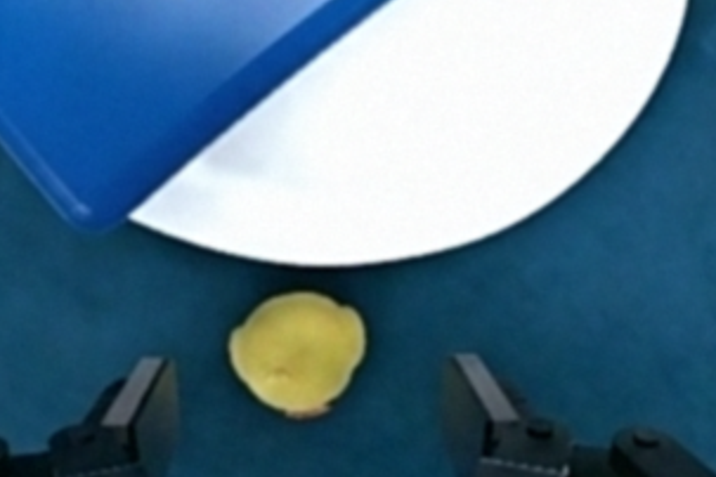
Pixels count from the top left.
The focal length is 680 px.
How wide must the gripper open to fit around the yellow rubber duck at pixel (310, 345), in inches? Reply in plain English.

Best guess: 1.3 inches.

Compute the depth of the yellow rubber duck at pixel (310, 345) in camera coordinates. Report lengths in inches. Reply in plain English.

The yellow rubber duck at pixel (310, 345) sits about 6.5 inches away.

